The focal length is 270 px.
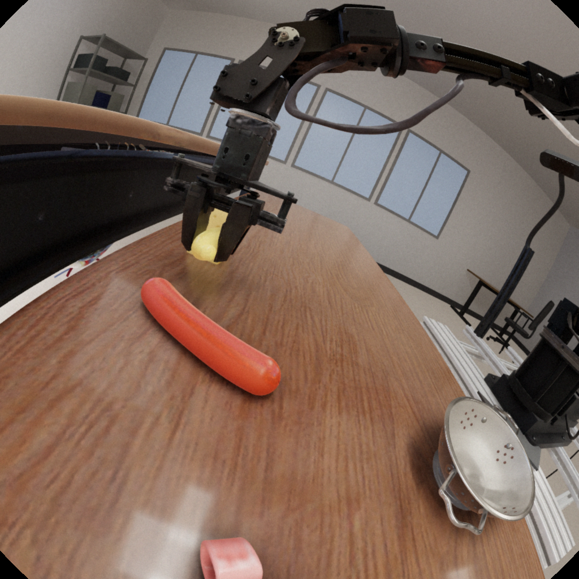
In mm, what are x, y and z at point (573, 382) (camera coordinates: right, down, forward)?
(318, 104, 165)

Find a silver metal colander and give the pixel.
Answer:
[484,445]

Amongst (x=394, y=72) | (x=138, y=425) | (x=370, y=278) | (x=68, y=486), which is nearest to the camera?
(x=68, y=486)

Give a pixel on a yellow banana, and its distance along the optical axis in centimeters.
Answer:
[201, 250], 16.8 centimeters

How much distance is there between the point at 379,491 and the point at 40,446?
169 mm

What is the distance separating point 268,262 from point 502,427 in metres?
0.319

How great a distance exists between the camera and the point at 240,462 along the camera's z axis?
108mm

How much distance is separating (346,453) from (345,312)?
187mm

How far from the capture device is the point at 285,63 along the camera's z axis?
0.130m

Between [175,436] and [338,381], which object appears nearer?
[175,436]

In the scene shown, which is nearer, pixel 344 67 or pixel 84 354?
pixel 84 354

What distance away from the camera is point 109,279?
18.1 centimetres

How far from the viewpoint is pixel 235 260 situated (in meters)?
0.310

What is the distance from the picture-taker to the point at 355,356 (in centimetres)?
23.1

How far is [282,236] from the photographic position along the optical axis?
49.1 cm

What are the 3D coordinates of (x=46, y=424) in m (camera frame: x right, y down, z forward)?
(-0.108, 0.060, 0.073)

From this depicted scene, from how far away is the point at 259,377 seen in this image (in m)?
0.138

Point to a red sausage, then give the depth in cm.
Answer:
(215, 342), 14.4 cm

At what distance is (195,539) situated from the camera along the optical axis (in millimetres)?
67

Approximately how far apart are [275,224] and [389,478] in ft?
0.614
